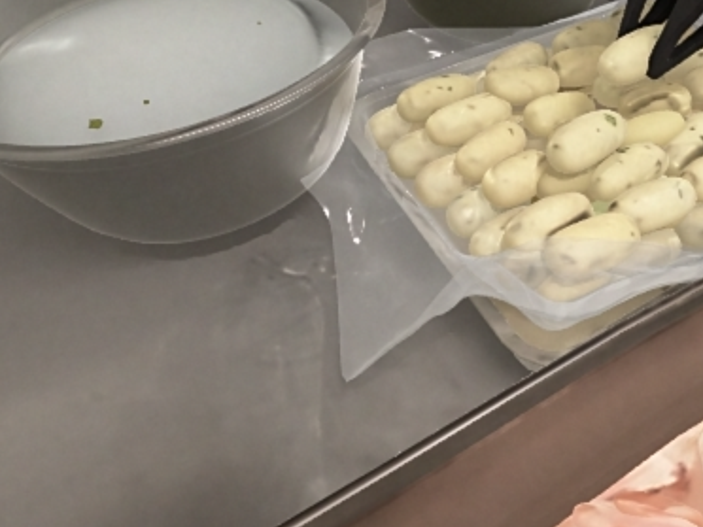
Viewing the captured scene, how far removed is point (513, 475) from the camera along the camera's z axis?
28.1 cm

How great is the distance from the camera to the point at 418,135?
0.45 metres

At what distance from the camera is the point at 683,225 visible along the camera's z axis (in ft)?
1.26

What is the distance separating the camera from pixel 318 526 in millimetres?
242

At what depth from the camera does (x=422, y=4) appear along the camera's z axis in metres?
0.55

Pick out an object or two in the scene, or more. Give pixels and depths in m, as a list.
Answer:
- cream dough ball (601, 125): 0.370 m

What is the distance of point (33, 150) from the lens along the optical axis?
1.134ft

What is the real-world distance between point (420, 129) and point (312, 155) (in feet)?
0.28

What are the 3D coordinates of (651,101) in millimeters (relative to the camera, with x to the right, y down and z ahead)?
(206, -112, 414)

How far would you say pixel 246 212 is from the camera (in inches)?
16.87

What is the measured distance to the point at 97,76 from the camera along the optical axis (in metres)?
0.46

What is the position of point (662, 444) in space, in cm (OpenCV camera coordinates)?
(16.6, 9.7, 33.1)

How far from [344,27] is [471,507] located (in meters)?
0.32
